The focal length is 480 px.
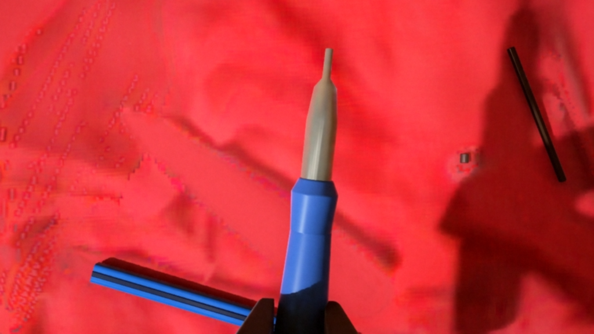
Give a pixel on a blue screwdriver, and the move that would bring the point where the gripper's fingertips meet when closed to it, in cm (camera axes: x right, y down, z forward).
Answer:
(318,157), offset (0.4, -3.6, -1.0)

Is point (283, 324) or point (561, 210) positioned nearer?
point (283, 324)

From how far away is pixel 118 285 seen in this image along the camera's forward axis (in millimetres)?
151

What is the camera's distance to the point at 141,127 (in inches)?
6.19

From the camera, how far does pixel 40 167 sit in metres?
0.154

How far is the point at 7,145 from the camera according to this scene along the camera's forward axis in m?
0.154

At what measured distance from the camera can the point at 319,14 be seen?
151 millimetres

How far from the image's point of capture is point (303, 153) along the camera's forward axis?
0.325 ft

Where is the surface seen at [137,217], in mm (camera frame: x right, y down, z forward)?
(-52, 16, 156)

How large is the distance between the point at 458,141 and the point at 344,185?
0.038 metres

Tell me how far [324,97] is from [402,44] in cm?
6.4

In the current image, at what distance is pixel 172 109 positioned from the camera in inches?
6.17

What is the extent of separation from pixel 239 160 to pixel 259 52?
35 mm

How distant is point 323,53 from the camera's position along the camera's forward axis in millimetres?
152

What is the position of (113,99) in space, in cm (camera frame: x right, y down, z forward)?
(-6.1, -2.2, 15.8)

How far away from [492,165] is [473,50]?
0.118 feet
